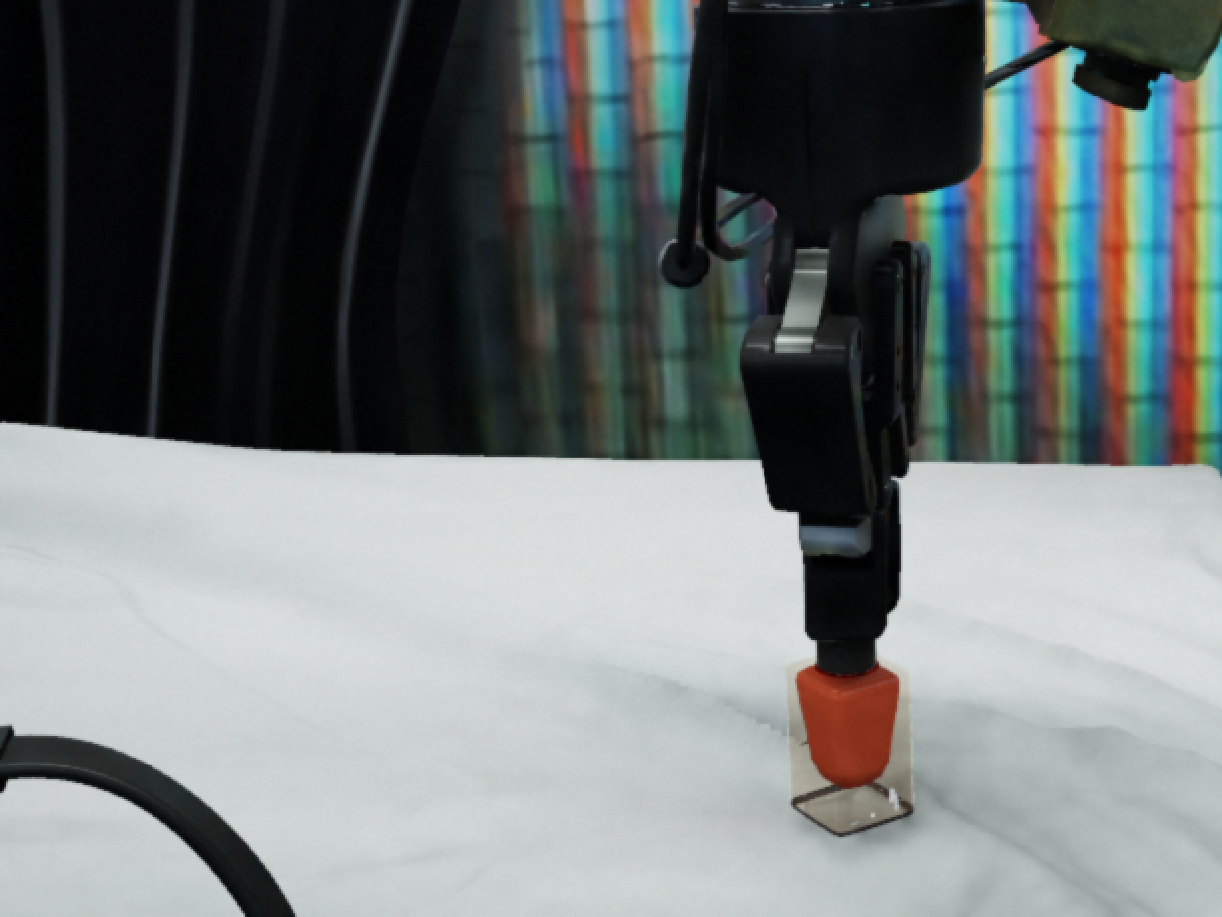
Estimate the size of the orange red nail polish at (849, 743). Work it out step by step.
Real size ≈ 4.5 cm
Edges: (847, 674), (852, 835)
Size in pixels = sqrt((852 - 847)^2 + (835 - 674)^2) = 161 px
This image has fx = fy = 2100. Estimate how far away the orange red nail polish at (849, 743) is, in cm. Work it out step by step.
Distance from the camera = focal length * real size / size in pixels = 2100 * 4.5 / 161 = 58.7 cm
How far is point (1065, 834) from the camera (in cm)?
60.3
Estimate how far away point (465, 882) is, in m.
0.585
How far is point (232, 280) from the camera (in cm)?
133.6
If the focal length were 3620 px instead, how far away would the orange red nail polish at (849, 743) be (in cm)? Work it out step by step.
Distance from the camera = focal length * real size / size in pixels = 3620 * 4.5 / 161 = 101.2 cm
